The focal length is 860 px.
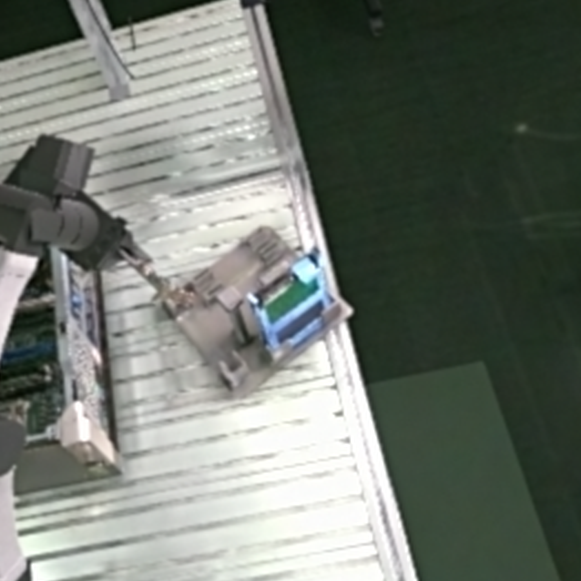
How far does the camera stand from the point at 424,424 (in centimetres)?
210.0

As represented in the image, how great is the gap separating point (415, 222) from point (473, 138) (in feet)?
1.00

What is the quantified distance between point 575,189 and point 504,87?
0.37m

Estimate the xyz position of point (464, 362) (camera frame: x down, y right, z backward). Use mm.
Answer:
(169, 404, -2159)

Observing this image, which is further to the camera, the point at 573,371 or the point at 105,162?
the point at 573,371

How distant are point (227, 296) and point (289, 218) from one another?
0.27 metres

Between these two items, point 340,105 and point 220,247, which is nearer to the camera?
point 220,247

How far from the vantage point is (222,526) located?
1.21m

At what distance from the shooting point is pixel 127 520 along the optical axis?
1.22 m

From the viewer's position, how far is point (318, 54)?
8.672 feet

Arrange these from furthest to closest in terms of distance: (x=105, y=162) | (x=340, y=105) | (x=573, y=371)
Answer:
(x=340, y=105) > (x=573, y=371) > (x=105, y=162)

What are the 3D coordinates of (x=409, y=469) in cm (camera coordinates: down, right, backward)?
(40.5, 26.1, -205.7)

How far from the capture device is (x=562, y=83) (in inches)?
98.07

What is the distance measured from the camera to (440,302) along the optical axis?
223.5 centimetres

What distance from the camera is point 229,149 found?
1492 mm

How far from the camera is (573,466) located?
2.03m

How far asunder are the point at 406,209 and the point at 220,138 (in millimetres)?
961
